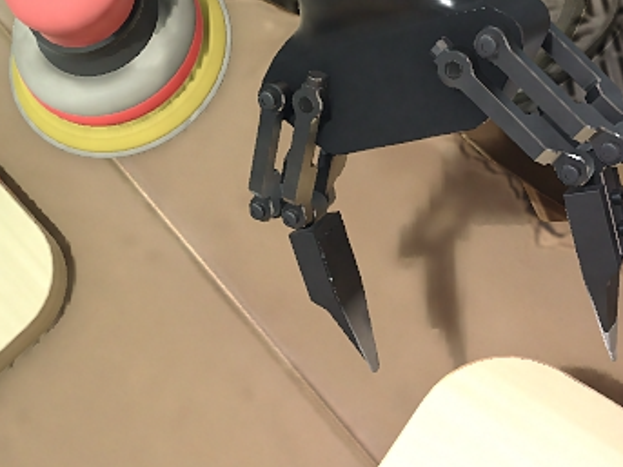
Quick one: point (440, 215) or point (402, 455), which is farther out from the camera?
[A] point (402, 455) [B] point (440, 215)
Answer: B
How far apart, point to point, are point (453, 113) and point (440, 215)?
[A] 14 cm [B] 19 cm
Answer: B
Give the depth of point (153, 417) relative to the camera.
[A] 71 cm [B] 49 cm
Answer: B
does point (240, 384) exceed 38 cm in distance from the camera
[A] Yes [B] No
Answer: A
